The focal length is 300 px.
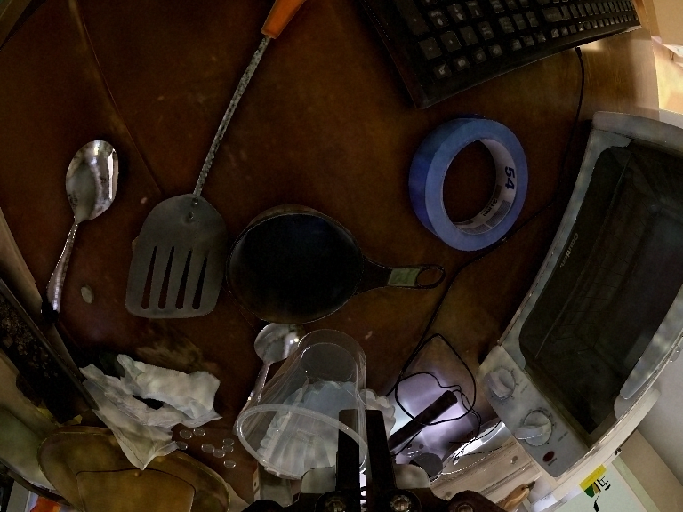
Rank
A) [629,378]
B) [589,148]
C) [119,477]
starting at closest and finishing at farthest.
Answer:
1. [629,378]
2. [589,148]
3. [119,477]

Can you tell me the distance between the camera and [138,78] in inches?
5.44

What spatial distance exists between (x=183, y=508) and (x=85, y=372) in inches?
11.31

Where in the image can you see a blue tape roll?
[453, 138]

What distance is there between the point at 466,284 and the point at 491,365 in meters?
0.125

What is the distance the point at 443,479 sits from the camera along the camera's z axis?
1273 mm

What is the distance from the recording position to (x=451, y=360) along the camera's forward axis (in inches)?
13.46

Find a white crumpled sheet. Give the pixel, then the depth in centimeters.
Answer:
[149, 434], 26.0 centimeters

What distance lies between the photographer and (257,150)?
0.184 metres

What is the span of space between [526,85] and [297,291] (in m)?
0.279

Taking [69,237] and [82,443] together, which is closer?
[69,237]

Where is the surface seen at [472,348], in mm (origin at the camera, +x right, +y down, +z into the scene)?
(170, 121, 344)

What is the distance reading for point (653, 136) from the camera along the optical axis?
0.145 meters

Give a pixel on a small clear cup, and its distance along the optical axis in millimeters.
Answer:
(300,424), 125 millimeters

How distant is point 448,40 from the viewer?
0.156 metres

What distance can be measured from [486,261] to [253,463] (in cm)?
41.4

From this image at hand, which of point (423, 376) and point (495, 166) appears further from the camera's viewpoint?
point (423, 376)

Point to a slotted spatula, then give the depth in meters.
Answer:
(191,225), 0.185 meters

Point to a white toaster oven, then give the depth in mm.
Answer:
(577, 341), 215 mm

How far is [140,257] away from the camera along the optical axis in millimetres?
166

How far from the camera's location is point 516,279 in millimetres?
308

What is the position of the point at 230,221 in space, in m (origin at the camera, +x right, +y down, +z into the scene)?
(-0.080, -0.025, 0.201)
